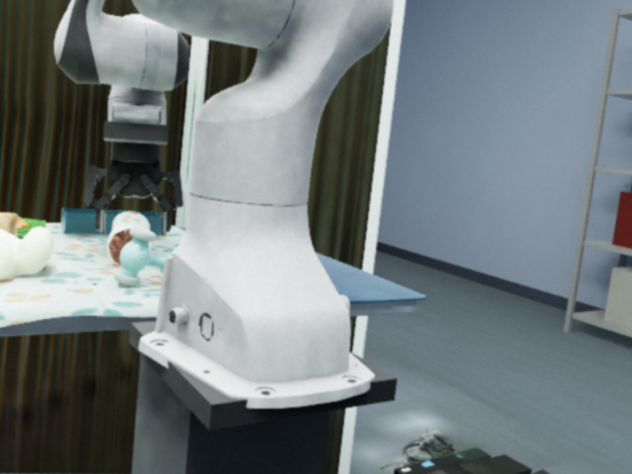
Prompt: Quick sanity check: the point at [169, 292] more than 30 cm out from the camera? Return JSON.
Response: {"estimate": true}

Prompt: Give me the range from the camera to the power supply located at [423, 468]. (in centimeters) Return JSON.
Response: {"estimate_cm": 187.7}

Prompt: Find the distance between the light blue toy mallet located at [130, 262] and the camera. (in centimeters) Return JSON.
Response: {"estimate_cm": 83.2}

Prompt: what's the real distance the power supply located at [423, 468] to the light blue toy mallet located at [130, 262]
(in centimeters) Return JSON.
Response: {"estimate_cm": 133.6}

